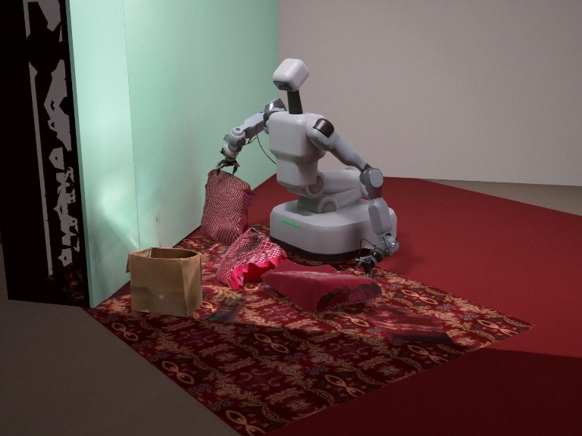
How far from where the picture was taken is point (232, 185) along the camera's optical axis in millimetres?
4268

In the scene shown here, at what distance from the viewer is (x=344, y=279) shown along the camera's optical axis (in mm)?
3339

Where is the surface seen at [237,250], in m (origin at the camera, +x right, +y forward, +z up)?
(-0.279, 3.899, -0.172)

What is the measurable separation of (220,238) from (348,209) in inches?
30.84

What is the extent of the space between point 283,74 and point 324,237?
85.4 centimetres

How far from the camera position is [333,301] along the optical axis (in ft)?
10.90

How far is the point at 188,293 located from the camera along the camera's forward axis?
3327mm

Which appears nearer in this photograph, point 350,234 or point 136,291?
point 136,291

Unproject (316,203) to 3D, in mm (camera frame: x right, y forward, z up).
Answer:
(136, 4010, 79)

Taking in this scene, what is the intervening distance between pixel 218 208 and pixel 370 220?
971mm

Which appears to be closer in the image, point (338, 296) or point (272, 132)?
point (338, 296)

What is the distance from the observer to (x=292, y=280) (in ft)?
11.24

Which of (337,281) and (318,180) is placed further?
(318,180)

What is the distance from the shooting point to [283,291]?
346.1 centimetres

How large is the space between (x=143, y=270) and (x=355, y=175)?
137.4cm

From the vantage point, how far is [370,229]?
3.98 meters

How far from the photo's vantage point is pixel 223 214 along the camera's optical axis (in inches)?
169.15
